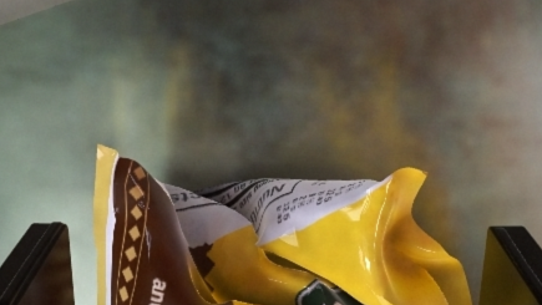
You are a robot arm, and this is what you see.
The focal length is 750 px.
[request] Tell me the along-axis distance from the gripper's tips to the point at (308, 87).
Options: 0.225 m | 0.029 m | 0.114 m | 0.058 m
[reply] 0.058 m
[request] Looking at the gripper, is the point at (308, 87) off to its left or its right?
Options: right | left
[reply] right
[request] Give me the in-plane correction for aiming the gripper at the point at (471, 288).
Options: 0.064 m to the right and 0.046 m down | 0.064 m to the left and 0.046 m up | 0.064 m to the right and 0.046 m up | 0.064 m to the left and 0.046 m down
[reply] 0.064 m to the right and 0.046 m down
[request] how far is the point at (471, 288) in front of gripper along the direction its pointing
Options: 0.127 m | 0.060 m | 0.087 m
[reply] 0.060 m
